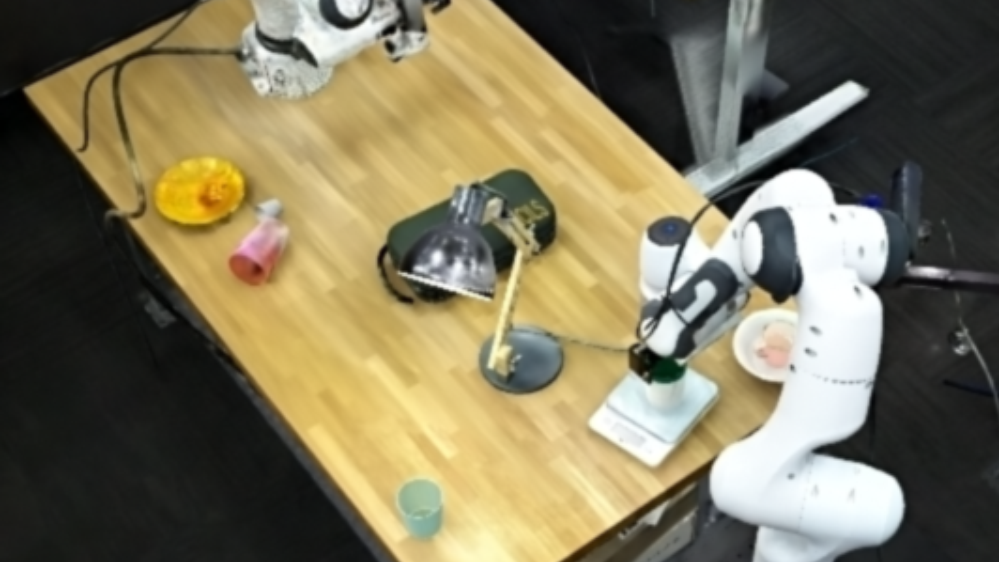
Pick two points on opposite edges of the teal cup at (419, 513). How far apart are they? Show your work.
Physical span ≈ 9.8 cm
Edges: (419, 477), (419, 537)
Span in the image = 537 − 477 = 60 px
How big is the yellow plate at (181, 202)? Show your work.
Physical span ≈ 16.7 cm
Edges: (156, 190), (243, 190)
Span in the image = 243 − 156 = 87 px
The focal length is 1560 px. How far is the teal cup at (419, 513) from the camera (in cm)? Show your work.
Depth = focal length × physical span ÷ span in the image = 1560 × 9.8 ÷ 60 = 254.8 cm
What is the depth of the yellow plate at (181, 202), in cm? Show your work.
Depth = focal length × physical span ÷ span in the image = 1560 × 16.7 ÷ 87 = 299.4 cm
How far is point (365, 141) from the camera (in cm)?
307.6
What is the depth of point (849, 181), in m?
3.98
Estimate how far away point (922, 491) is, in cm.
346.1
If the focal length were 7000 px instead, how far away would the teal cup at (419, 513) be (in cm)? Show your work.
Depth = focal length × physical span ÷ span in the image = 7000 × 9.8 ÷ 60 = 1143.3 cm
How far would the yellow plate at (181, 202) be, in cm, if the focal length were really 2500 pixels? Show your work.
Depth = focal length × physical span ÷ span in the image = 2500 × 16.7 ÷ 87 = 479.9 cm
